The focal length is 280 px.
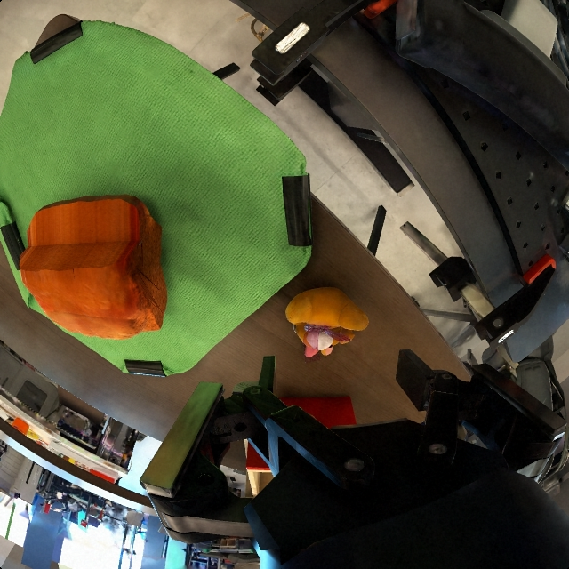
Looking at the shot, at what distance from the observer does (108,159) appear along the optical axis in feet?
0.49

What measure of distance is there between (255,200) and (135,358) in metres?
0.21

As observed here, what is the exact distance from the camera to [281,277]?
20.3 centimetres

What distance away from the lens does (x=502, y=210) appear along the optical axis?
0.16 meters

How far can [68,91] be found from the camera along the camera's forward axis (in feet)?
0.38

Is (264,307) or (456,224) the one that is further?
(264,307)

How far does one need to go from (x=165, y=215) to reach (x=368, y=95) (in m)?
0.15

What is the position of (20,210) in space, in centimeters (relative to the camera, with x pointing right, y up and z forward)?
(-23.9, 6.7, 16.2)

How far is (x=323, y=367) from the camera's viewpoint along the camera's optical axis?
0.882ft

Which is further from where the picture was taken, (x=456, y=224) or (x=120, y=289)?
(x=456, y=224)

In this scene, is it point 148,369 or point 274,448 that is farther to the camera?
point 148,369

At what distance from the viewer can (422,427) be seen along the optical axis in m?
0.08

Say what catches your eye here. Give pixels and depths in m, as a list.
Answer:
- orange plush toy (326,311): 0.192 m

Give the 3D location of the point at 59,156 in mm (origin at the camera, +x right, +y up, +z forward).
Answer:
(-169, 96, 143)

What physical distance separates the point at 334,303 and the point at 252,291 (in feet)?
0.21

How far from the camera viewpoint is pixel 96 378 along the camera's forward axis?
29.4 cm

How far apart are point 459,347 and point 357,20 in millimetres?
1636

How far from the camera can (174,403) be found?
31.3 cm
